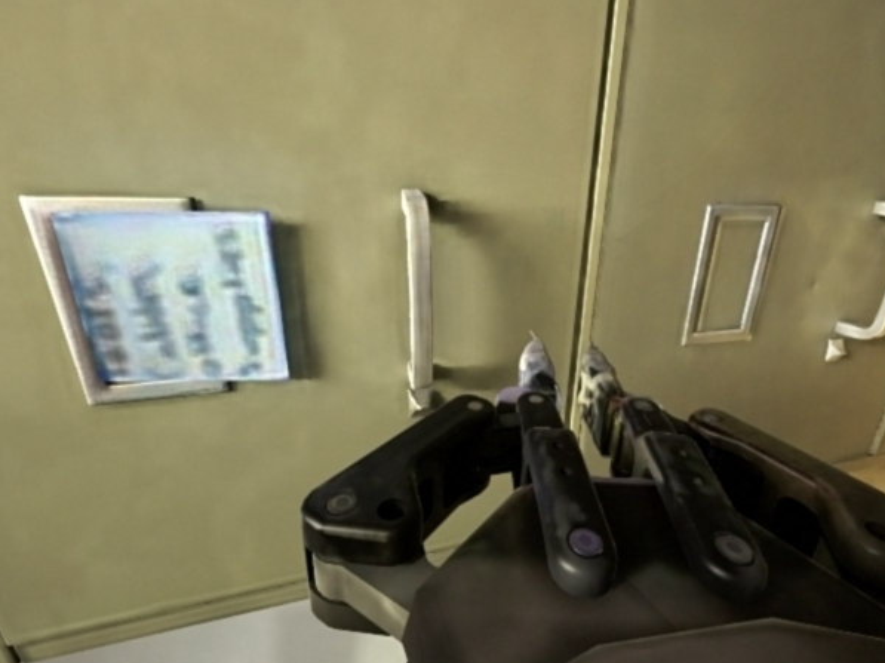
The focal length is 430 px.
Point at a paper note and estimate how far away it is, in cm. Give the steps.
Pixel: (157, 294)
Opposite edges: (169, 212), (169, 381)
Size in pixels = 381 − 212 = 169 px
Actual size ≈ 7.5 cm
Distance from the camera = focal length × actual size ÷ size in pixels = 430 × 7.5 ÷ 169 = 19.1 cm
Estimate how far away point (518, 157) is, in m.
0.207
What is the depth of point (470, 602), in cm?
6.7
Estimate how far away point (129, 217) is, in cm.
16.8
